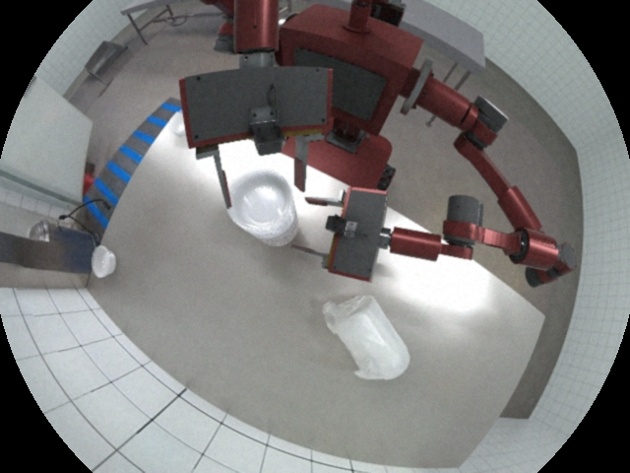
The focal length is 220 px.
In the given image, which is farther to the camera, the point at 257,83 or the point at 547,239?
the point at 547,239

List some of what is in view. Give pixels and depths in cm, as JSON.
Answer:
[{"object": "clear plastic container", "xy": [259, 198], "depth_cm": 37.7}]

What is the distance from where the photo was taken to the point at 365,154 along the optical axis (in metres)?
1.13

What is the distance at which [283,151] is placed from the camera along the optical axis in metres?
1.12

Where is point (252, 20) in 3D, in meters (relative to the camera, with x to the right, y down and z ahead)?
(-0.058, -0.202, 0.133)

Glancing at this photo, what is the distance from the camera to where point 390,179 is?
4.205ft

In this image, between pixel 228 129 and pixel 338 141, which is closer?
pixel 228 129

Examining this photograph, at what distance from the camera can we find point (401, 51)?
33.6cm

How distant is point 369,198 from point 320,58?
13.76 inches

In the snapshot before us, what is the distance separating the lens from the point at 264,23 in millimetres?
138

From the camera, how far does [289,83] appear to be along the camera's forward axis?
0.19m

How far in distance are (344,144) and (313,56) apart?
74.1 centimetres

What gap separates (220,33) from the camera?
1.437ft

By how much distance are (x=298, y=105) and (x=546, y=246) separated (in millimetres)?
475

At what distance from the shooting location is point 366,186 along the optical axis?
3.613 ft

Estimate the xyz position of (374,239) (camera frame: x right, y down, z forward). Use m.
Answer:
(0.099, 0.006, 0.363)

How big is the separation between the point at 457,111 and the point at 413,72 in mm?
139

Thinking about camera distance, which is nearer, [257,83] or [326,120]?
[257,83]
